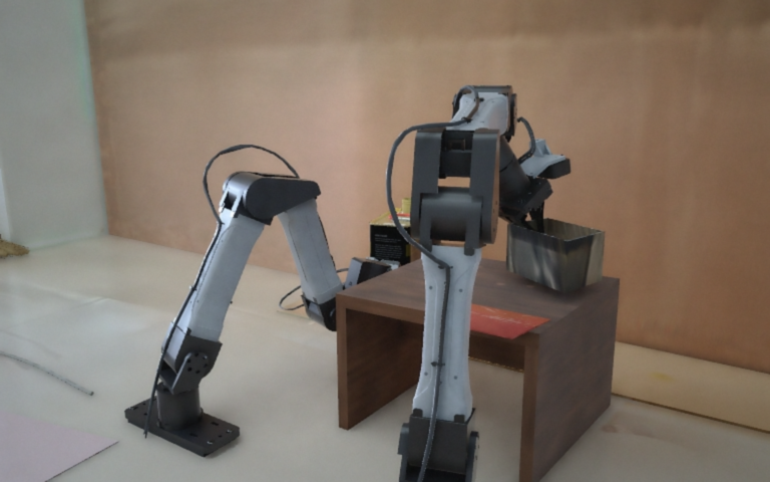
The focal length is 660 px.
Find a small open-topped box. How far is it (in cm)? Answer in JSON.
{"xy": [552, 257], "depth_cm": 93.9}
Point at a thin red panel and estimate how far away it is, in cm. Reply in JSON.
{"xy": [483, 319], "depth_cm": 86.5}
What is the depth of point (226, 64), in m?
1.833
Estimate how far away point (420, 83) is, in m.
1.496
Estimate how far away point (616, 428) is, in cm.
102.8
